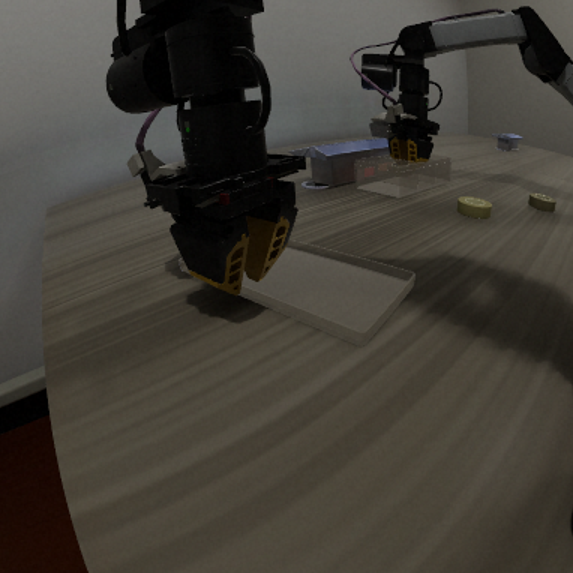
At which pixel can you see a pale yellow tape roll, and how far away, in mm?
(470, 209), 422 mm

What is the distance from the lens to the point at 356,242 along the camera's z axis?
1.203 ft

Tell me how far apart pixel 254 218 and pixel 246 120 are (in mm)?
80

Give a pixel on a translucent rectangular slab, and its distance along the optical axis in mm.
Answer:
[314, 275], 300 mm

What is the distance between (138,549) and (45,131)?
3.446 feet

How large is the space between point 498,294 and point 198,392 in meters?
0.257

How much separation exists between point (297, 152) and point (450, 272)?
1.327ft

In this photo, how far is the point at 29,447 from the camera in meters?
0.857

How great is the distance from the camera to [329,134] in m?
1.392

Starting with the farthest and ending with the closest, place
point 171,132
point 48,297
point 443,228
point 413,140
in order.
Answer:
point 171,132
point 413,140
point 443,228
point 48,297

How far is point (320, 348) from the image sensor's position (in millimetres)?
218

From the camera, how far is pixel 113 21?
69.3 cm

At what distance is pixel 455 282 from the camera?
278mm

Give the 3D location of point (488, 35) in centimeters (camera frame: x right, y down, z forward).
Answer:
(36.6, -43.0, 39.1)

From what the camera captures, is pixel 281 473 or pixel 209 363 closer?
pixel 281 473

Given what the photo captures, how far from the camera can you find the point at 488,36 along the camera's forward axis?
393 mm

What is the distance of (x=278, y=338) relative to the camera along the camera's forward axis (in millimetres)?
230

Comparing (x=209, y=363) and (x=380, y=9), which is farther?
(x=380, y=9)

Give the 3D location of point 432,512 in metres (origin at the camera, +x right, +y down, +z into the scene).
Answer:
(0.067, 0.098, 0.114)
